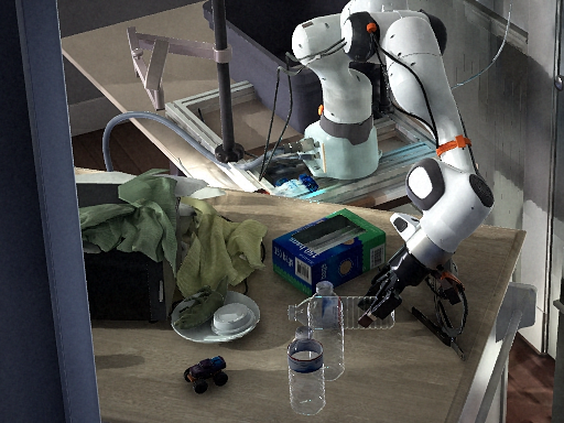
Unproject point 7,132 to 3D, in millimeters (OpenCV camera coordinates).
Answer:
(-352, -101, 1953)

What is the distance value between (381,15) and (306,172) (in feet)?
2.140

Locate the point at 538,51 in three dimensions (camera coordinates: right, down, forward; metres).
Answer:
(0.656, -0.410, 3.907)

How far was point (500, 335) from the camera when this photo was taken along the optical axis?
10.544 feet

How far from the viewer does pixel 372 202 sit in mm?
3578

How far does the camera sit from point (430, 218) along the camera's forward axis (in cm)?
282.6

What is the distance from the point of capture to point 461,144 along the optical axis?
9.733ft

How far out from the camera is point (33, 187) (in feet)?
6.584

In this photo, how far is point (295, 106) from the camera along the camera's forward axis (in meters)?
3.794

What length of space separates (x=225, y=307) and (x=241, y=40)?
1.107 m

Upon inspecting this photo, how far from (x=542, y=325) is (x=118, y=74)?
1.370 m

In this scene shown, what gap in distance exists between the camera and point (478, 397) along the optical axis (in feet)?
10.213

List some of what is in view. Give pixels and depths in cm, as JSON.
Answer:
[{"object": "green towel", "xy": [151, 213], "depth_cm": 292.0}, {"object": "water bottle", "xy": [300, 351], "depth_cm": 266.0}, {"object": "lid", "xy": [231, 314], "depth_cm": 294.8}]

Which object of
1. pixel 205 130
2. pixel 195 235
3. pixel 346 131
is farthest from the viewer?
pixel 205 130

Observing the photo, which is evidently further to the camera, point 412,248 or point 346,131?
point 346,131

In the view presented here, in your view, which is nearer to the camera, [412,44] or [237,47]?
[412,44]

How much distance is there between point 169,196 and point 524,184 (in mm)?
1473

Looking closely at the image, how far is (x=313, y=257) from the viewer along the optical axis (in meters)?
3.012
